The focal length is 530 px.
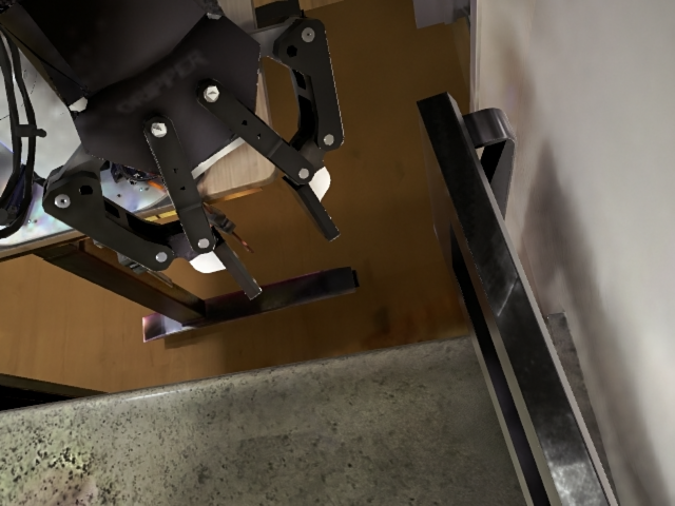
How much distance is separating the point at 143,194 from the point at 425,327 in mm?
920

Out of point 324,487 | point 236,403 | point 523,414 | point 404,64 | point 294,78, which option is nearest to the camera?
point 294,78

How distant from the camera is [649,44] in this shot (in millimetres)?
247

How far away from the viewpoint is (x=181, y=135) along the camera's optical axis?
0.22 m

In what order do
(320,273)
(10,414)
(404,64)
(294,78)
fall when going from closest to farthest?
(294,78) → (10,414) → (320,273) → (404,64)

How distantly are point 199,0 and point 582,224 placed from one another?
1.060ft

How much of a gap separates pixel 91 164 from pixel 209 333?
1483mm

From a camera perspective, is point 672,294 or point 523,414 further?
point 523,414

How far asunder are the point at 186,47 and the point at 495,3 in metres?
0.46

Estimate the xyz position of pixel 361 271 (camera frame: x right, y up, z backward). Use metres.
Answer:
(0.072, -0.056, -1.610)

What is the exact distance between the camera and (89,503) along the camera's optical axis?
0.65m

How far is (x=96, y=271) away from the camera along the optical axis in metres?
1.13

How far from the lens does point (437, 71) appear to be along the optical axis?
181.0 centimetres

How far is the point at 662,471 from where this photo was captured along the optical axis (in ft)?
1.09

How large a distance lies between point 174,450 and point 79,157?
52.2cm

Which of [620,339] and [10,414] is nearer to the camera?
[620,339]

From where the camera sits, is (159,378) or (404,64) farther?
(404,64)

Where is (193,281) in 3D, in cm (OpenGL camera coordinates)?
(-46.6, -9.4, -172.3)

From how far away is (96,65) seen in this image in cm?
18.4

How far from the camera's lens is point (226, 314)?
1.52 m

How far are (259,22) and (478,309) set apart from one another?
1.67 m

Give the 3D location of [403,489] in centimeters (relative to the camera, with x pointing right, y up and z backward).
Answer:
(7.2, -25.7, -57.8)

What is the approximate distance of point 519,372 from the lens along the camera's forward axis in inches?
13.07
